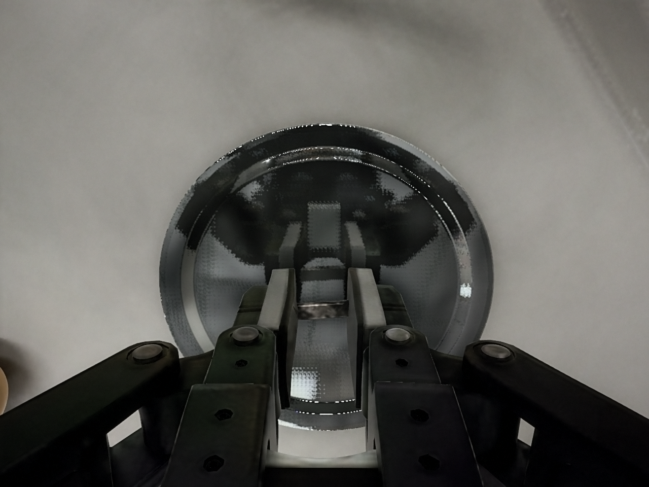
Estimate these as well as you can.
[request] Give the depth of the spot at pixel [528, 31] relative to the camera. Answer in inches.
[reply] 6.3 in.
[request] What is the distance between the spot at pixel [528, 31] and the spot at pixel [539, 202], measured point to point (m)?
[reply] 0.058 m.
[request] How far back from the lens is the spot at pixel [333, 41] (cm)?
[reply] 16.2 cm.
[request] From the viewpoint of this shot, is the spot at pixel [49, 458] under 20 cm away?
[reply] Yes.
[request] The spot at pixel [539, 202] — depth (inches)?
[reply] 7.0 in.
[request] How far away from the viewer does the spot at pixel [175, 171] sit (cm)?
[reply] 17.8 cm.
